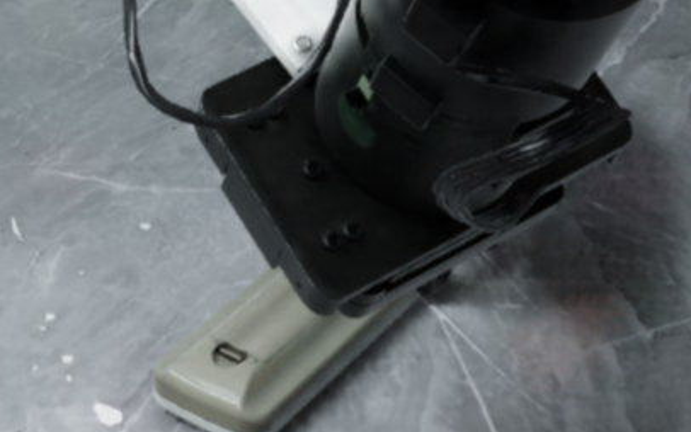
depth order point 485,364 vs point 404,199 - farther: point 485,364
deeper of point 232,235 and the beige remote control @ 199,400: point 232,235
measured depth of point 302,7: 47.6 cm
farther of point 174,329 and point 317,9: point 174,329
